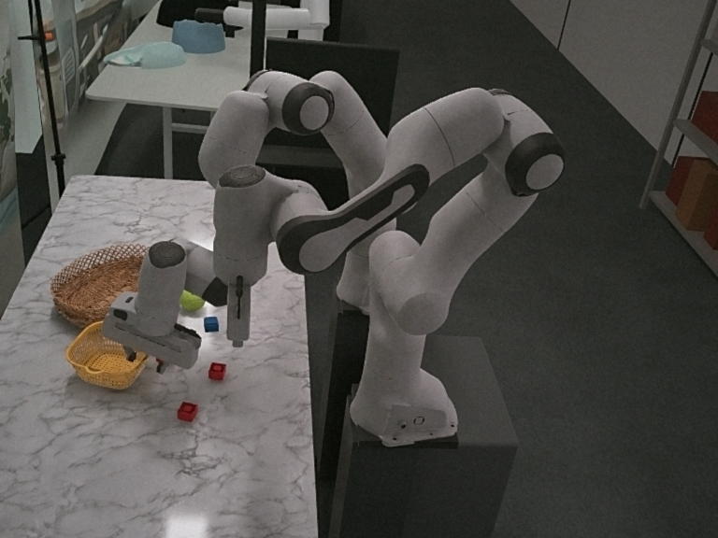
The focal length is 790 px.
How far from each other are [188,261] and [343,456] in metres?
0.55

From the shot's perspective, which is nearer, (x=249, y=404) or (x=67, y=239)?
(x=249, y=404)

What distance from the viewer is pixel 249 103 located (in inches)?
60.02

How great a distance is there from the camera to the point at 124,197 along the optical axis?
7.656 ft

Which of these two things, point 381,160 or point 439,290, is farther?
point 381,160

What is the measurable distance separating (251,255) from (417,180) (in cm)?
28.3

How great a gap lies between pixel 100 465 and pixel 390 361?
1.874 ft

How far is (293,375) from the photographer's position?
1.74 metres

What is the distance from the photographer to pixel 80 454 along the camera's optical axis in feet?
4.86

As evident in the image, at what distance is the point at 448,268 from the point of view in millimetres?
1390

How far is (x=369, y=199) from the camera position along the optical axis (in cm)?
118.0

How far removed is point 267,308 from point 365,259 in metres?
0.27

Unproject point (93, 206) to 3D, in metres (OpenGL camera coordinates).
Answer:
(-0.762, 0.178, -2.266)

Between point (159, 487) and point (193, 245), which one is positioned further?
point (193, 245)

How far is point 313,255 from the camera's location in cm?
116.8

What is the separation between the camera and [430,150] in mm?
1220

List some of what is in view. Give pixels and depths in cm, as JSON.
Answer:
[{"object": "yellow plastic basket", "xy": [93, 374], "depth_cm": 157.1}, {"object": "brown wicker basket", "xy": [113, 282], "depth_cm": 194.0}]

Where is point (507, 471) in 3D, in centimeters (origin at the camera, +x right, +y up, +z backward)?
(33.8, -46.2, -180.5)
